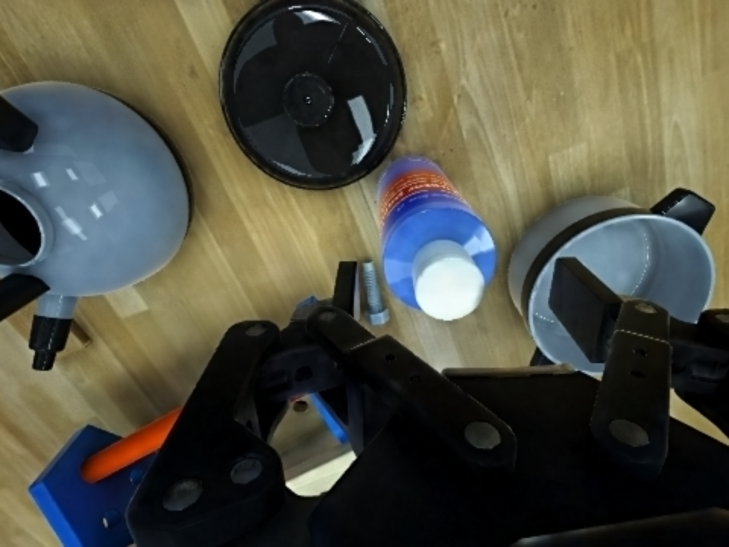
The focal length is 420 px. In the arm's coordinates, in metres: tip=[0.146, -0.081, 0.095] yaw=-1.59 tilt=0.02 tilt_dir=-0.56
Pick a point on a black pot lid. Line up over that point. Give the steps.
Black pot lid: at (327, 81)
Where the gripper would land: (414, 186)
Error right in the picture ≈ -0.057 m
Error up in the picture ≈ 0.072 m
Picture right, in the arm's axes = (cos(yaw), sin(yaw)) = (cos(-1.59), sin(-1.59)) = (-0.019, -1.000)
Picture up, in the arm's axes = (-sin(yaw), cos(yaw)) = (1.000, -0.019)
Move = error right × picture right + error up × picture up = -0.057 × (-0.019, -1.000) + 0.072 × (1.000, -0.019) = (0.073, 0.056) m
Target = tip + move = (0.146, -0.081) + (0.073, 0.056) = (0.219, -0.025) m
Distance to move = √(0.073² + 0.056²) = 0.092 m
Lined up before moving (within 0.02 m)? 0.092 ≥ 0.02, so no
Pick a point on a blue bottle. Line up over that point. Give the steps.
Blue bottle: at (410, 180)
Where the gripper would land: (414, 186)
Error right in the picture ≈ -0.009 m
Error up in the picture ≈ 0.021 m
Picture right, in the arm's axes = (cos(yaw), sin(yaw)) = (cos(-1.59), sin(-1.59)) = (-0.019, -1.000)
Picture up, in the arm's axes = (-sin(yaw), cos(yaw)) = (1.000, -0.019)
Move = error right × picture right + error up × picture up = -0.009 × (-0.019, -1.000) + 0.021 × (1.000, -0.019) = (0.021, 0.009) m
Target = tip + move = (0.146, -0.081) + (0.021, 0.009) = (0.167, -0.072) m
Distance to move = √(0.021² + 0.009²) = 0.023 m
Lined up before moving (within 0.02 m)? 0.023 ≥ 0.02, so no
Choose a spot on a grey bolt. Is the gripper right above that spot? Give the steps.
Grey bolt: at (374, 300)
Where the gripper would land: (414, 186)
Error right in the picture ≈ -0.031 m
Error up in the picture ≈ -0.088 m
Picture right, in the arm's axes = (cos(yaw), sin(yaw)) = (cos(-1.59), sin(-1.59)) = (-0.019, -1.000)
Picture up, in the arm's axes = (-sin(yaw), cos(yaw)) = (1.000, -0.019)
Move = error right × picture right + error up × picture up = -0.031 × (-0.019, -1.000) + (-0.088) × (1.000, -0.019) = (-0.087, 0.033) m
Target = tip + move = (0.146, -0.081) + (-0.087, 0.033) = (0.059, -0.048) m
Distance to move = √((-0.087)² + 0.033²) = 0.093 m
Lined up (within 0.02 m)? 0.093 ≥ 0.02, so no
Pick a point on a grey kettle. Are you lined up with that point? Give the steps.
Grey kettle: at (64, 236)
Where the gripper would land: (414, 186)
Error right in the picture ≈ -0.201 m
Error up in the picture ≈ -0.003 m
Picture right, in the arm's axes = (cos(yaw), sin(yaw)) = (cos(-1.59), sin(-1.59)) = (-0.019, -1.000)
Picture up, in the arm's axes = (-sin(yaw), cos(yaw)) = (1.000, -0.019)
Move = error right × picture right + error up × picture up = -0.201 × (-0.019, -1.000) + (-0.003) × (1.000, -0.019) = (0.001, 0.201) m
Target = tip + move = (0.146, -0.081) + (0.001, 0.201) = (0.147, 0.120) m
Distance to move = √(0.001² + 0.201²) = 0.201 m
Lined up (within 0.02 m)? 0.201 ≥ 0.02, so no
